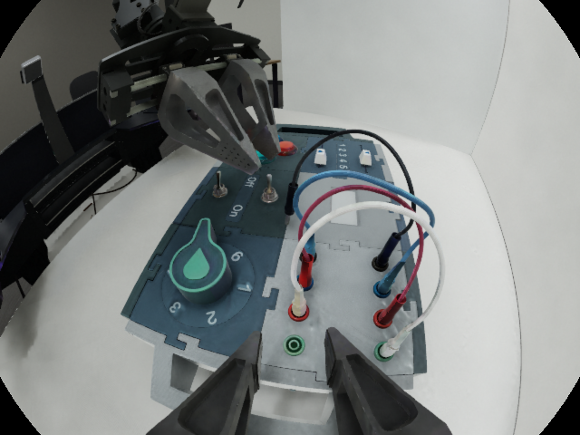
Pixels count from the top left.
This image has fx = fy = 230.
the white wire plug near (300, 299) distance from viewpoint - 4.8 in
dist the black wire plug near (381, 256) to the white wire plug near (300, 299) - 2.8 in
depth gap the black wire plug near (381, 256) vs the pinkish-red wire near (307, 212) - 1.6 in
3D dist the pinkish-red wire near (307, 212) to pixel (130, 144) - 22.2 in
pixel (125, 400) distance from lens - 5.4 in
